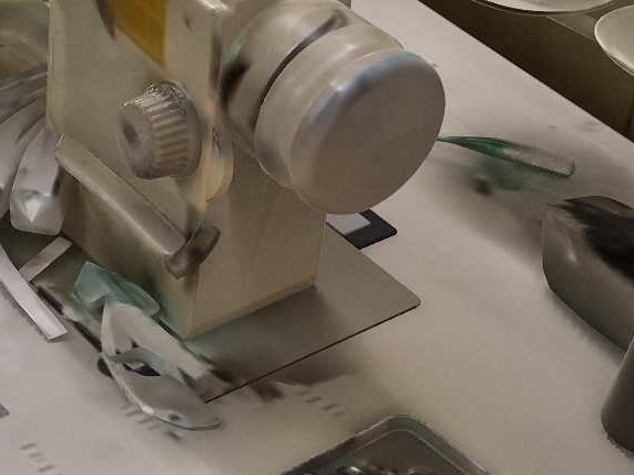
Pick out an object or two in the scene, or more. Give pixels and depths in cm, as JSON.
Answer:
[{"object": "sewing machine handwheel", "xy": [337, 98], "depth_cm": 89.0}, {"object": "sewing machine reverse bar", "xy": [162, 243], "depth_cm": 97.1}]

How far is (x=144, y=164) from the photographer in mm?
959

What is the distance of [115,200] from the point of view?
0.993 metres

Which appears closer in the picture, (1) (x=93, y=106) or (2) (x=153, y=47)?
(2) (x=153, y=47)

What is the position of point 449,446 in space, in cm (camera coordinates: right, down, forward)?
(6.8, 10.8, 97.4)

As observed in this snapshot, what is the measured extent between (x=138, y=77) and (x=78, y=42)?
2.18 inches

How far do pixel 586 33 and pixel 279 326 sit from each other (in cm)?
25.8

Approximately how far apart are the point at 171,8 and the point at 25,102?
0.675 ft

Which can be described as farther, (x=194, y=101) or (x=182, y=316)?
(x=182, y=316)

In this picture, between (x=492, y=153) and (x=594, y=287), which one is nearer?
(x=594, y=287)

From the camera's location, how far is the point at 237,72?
93.0cm

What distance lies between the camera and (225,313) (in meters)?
1.036

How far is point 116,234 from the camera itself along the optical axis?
3.446 ft

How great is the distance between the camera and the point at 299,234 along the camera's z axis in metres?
1.044

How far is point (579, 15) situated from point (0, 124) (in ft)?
1.142

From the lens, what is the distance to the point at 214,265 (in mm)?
1007

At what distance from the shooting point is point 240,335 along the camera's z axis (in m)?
1.040

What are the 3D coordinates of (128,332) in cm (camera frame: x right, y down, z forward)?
(-10.1, 5.1, 101.2)
